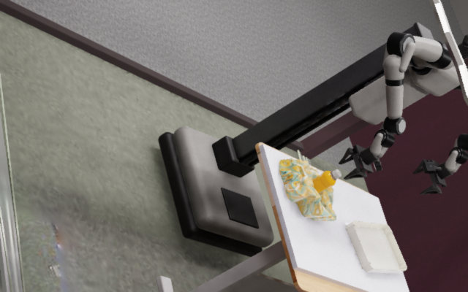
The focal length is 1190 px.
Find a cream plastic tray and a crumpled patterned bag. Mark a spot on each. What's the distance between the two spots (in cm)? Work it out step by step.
Cream plastic tray: at (384, 254), depth ≈ 462.2 cm
Crumpled patterned bag: at (297, 171), depth ≈ 424.2 cm
Gap across the image ≈ 48.9 cm
Depth gap = 462.2 - 424.2 = 38.0 cm
Distance = √(gap across the image² + depth gap²) = √(48.9² + 38.0²) = 61.9 cm
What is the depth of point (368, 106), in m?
4.554
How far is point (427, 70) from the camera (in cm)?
439.4
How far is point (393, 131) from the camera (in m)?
4.165
